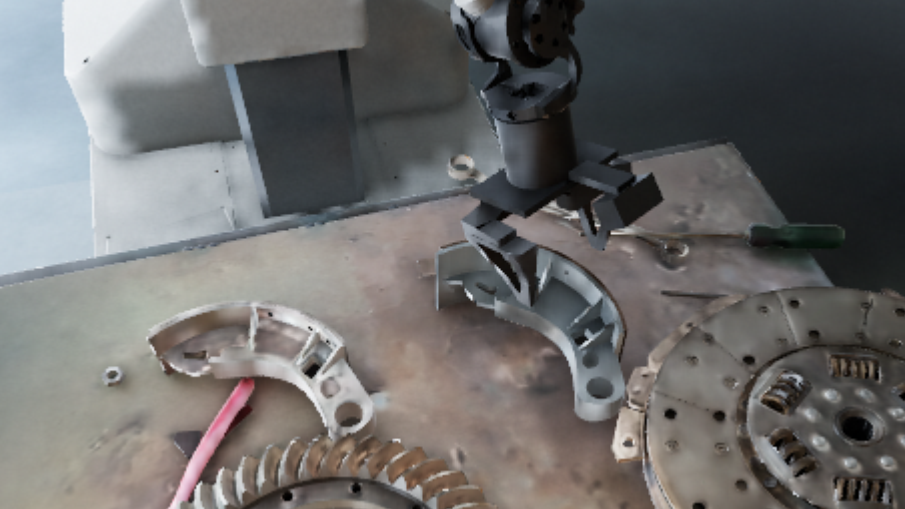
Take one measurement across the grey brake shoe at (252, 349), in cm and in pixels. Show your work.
Actual span ≈ 17.3 cm
Edge pixels: (172, 318), (368, 394)
Span in pixels = √((368 − 172)² + (394 − 318)²) = 210 px
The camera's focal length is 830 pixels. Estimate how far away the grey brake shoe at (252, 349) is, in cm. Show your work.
Distance from the camera = focal length × actual span / span in pixels = 830 × 17.3 / 210 = 68.4 cm
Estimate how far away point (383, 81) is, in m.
1.058
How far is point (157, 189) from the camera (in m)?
0.998
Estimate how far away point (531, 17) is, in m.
0.548
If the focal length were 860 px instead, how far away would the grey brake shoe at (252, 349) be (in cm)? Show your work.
Distance from the camera = focal length × actual span / span in pixels = 860 × 17.3 / 210 = 70.8 cm
